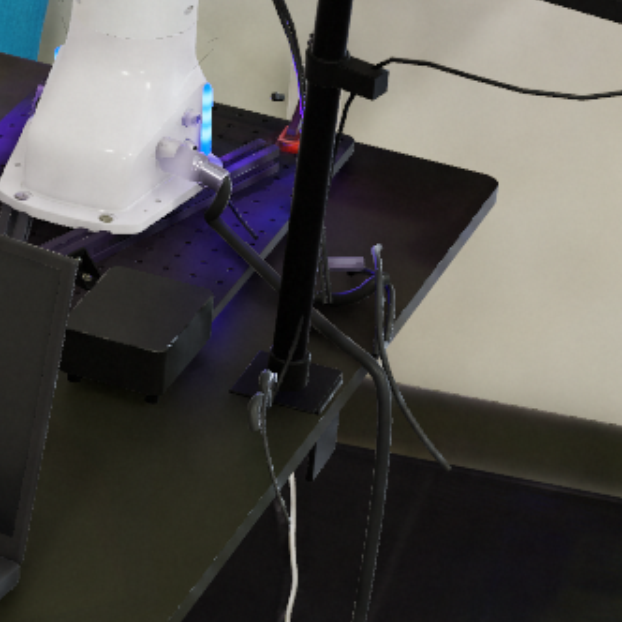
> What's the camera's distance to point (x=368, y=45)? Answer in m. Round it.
4.3
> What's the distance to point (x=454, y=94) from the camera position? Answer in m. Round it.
4.3
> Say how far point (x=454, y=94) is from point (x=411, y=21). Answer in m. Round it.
0.1
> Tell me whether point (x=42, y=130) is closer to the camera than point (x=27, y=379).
no
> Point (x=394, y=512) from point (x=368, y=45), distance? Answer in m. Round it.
0.6
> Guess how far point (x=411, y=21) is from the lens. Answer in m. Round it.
4.2
